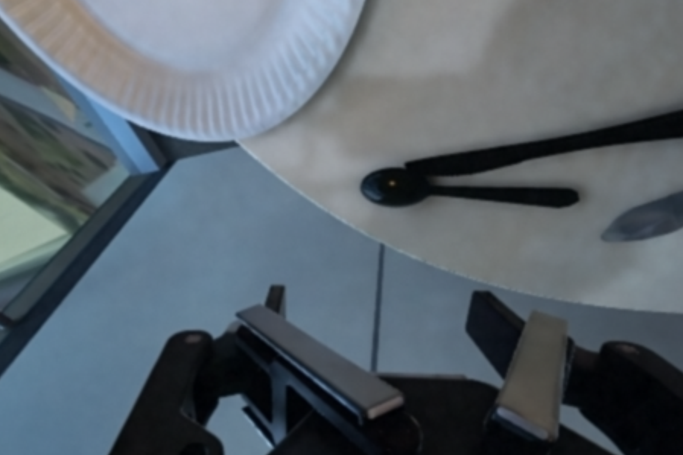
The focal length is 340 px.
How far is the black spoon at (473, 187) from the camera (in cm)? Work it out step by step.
Actual span ~ 14.1 cm
Edge pixels: (360, 187), (568, 187)
Span in pixels = 568 - 360 = 208 px
Depth = focal length * actual span / span in pixels = 340 * 14.1 / 208 = 23.0 cm
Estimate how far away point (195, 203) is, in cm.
125.0
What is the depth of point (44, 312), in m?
1.05
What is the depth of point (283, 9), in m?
0.19
